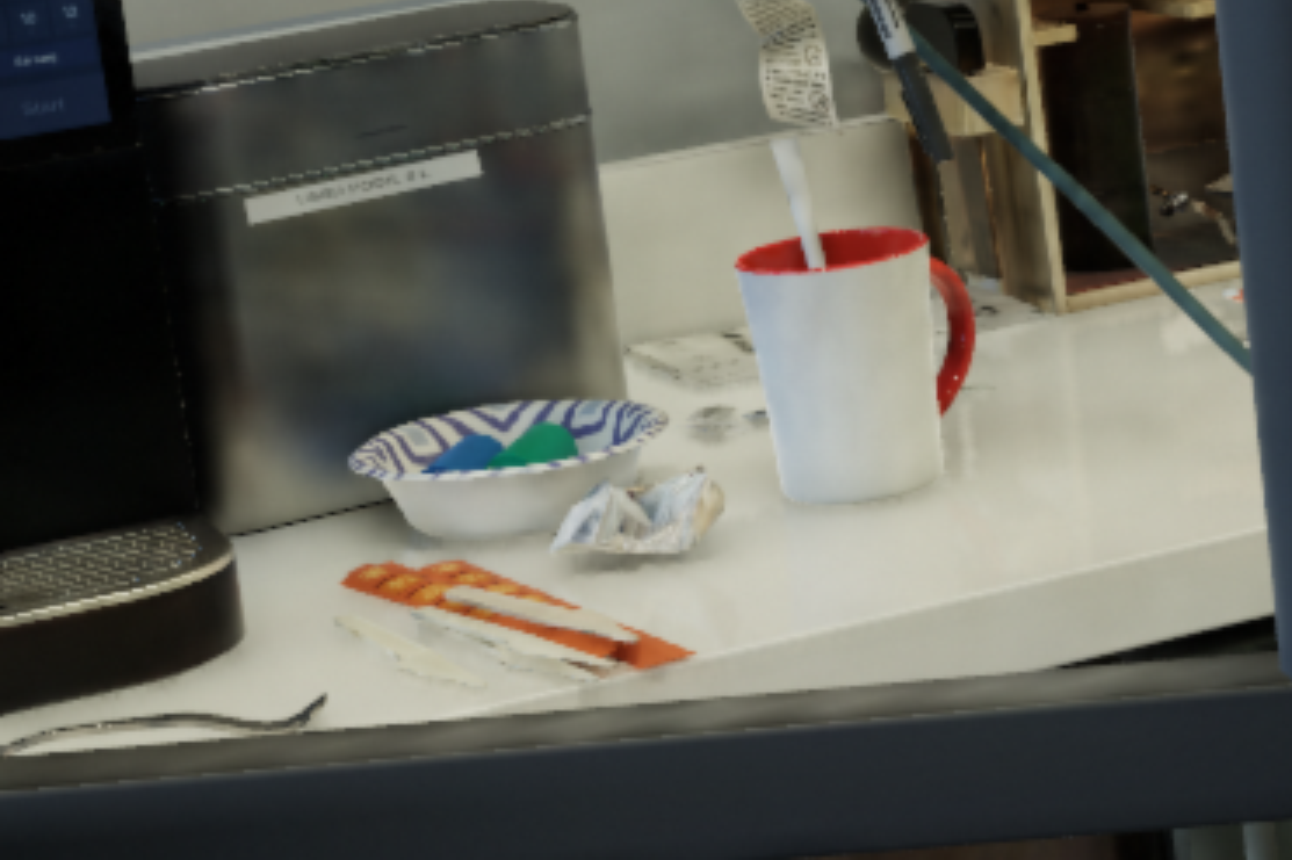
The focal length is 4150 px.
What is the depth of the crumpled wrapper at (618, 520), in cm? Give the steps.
Actual size ≈ 7.7 cm
Endpoints: (557, 532), (724, 501)
Size in the image = sqrt((724 - 557)^2 + (532 - 501)^2) = 170 px
Distance = focal length * actual size / size in the image = 4150 * 7.7 / 170 = 188.0 cm
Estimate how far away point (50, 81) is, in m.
1.801
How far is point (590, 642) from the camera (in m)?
1.688
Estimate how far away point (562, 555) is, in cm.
186.2
